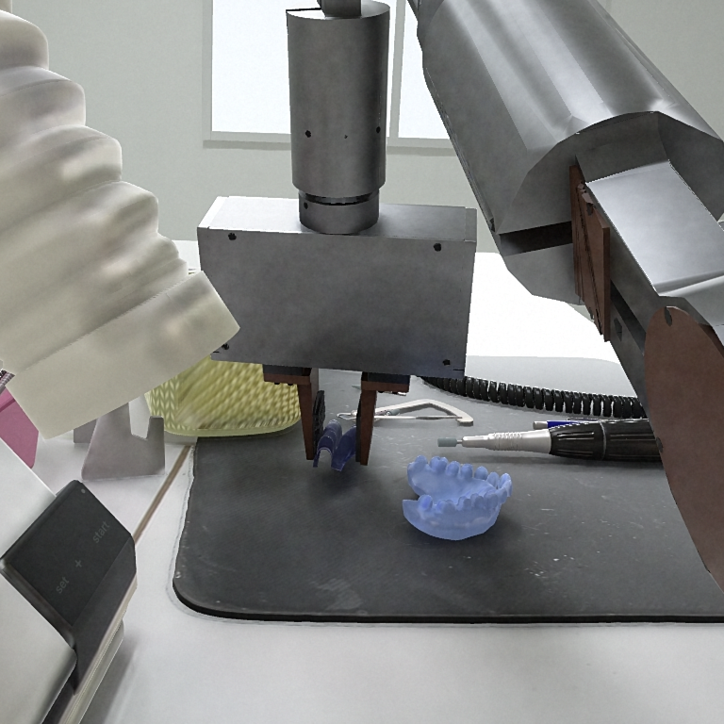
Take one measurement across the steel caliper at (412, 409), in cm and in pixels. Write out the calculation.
Physical size ~ 6.7 cm
Opposite edges: (378, 408), (462, 411)
Size in the image = sqrt((462 - 378)**2 + (411 - 408)**2) = 84 px
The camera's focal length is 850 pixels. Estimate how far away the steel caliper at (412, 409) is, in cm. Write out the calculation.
Depth = focal length * physical size / size in the image = 850 * 6.7 / 84 = 67.8 cm
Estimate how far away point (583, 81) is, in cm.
20.7
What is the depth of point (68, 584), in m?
0.29
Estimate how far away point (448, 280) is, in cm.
43.5
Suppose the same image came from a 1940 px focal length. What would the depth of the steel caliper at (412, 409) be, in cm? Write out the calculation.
Depth = focal length * physical size / size in the image = 1940 * 6.7 / 84 = 154.7 cm
